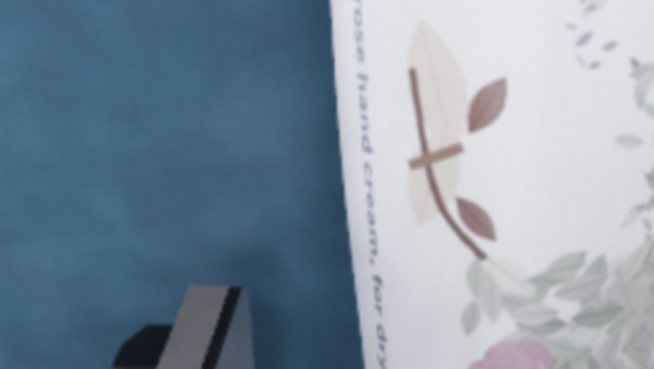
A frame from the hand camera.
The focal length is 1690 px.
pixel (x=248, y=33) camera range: 9.2 in
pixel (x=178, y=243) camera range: 9.7 in
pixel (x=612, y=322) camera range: 8.5 in
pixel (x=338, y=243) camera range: 9.6 in
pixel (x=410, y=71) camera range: 8.2 in
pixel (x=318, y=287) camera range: 9.8 in
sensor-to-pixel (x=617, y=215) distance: 8.3 in
